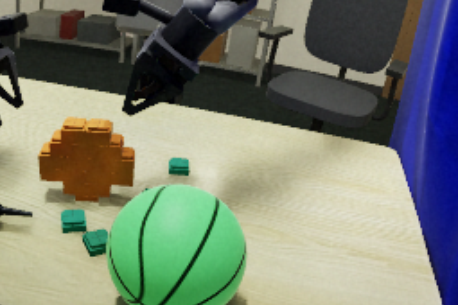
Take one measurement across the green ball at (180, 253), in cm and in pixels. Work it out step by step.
True span ≈ 12.9 cm
Endpoints: (106, 253), (247, 253)
Apparent span = 247 - 106 = 141 px
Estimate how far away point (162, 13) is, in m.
0.497
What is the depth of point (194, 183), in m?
0.662
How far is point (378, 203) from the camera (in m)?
0.712
